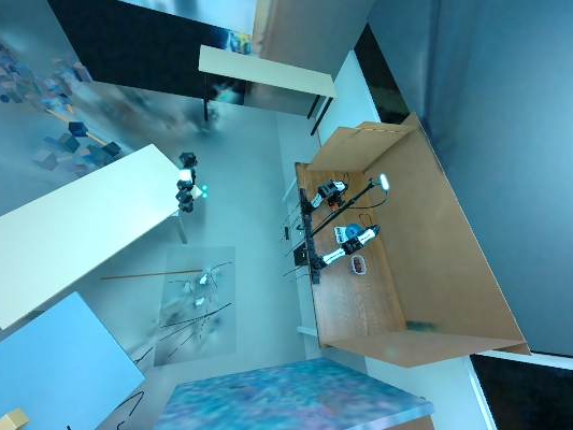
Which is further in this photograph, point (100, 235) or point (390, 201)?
point (390, 201)

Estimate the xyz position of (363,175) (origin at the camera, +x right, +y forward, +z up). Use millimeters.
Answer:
(878, 2383, 450)

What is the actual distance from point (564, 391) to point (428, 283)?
70.9cm

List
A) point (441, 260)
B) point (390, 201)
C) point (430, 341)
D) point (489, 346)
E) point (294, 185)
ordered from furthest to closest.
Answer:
1. point (294, 185)
2. point (390, 201)
3. point (441, 260)
4. point (430, 341)
5. point (489, 346)

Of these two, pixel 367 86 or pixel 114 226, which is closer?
pixel 114 226

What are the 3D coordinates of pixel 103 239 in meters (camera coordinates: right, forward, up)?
(-1.265, 1.379, -0.166)

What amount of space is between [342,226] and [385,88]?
1.533 meters

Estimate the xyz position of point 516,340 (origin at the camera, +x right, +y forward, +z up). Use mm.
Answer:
(1226, 1152, -667)

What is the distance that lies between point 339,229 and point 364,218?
1.183 ft

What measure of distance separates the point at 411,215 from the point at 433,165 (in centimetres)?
42.6

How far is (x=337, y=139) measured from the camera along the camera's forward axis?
1.772 m

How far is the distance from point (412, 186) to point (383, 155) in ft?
1.623

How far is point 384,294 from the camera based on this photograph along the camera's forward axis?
1.842 meters

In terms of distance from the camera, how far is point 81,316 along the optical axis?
1.177 meters

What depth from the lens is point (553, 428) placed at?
1.065 meters

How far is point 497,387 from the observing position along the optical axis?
126.8 centimetres

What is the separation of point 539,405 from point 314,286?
127.5 centimetres

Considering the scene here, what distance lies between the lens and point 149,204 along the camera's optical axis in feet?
5.133

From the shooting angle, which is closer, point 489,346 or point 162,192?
point 489,346

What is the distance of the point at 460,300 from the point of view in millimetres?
1410

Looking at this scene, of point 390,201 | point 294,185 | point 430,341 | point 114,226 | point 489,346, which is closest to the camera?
point 489,346

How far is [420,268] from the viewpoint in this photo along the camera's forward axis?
168.4cm

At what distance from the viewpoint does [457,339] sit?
1301 millimetres
